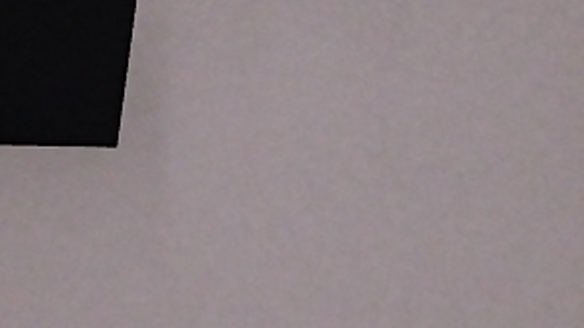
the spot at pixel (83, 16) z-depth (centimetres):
380
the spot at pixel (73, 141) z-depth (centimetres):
407
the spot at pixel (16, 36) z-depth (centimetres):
383
